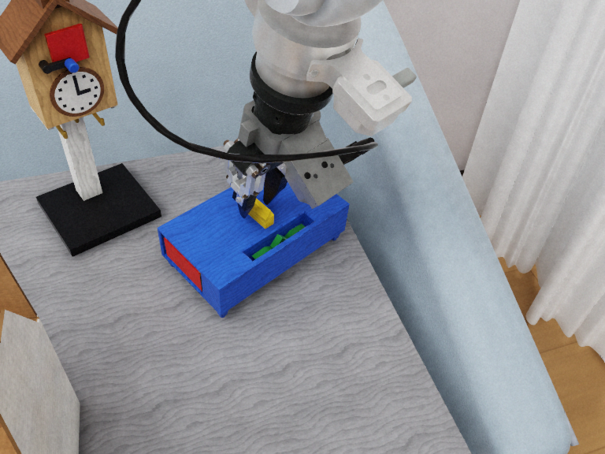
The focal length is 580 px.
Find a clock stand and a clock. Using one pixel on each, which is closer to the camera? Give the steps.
Clock stand: at (90, 192), depth: about 68.1 cm
Clock: at (63, 39), depth: about 48.4 cm
Compare the depths: 48.4 < 68.1
Closer to the camera: clock
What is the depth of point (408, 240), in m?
0.665
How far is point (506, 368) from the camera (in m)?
0.581
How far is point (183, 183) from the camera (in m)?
0.733
